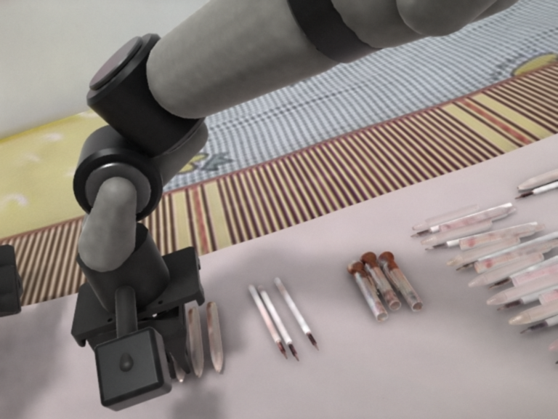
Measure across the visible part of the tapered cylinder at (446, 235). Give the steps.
True span ≈ 7.3 cm
Edge pixels: (420, 243), (491, 222)
Apparent span = √((491 - 420)² + (243 - 222)²) = 74 px
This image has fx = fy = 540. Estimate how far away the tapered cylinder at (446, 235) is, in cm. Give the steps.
Distance = focal length × true span / apparent span = 540 × 7.3 / 74 = 53.3 cm
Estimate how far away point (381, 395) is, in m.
0.420
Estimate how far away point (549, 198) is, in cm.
56.4
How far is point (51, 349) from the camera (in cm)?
55.0
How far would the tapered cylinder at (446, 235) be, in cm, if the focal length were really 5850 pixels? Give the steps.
Distance = focal length × true span / apparent span = 5850 × 7.3 / 74 = 577.1 cm
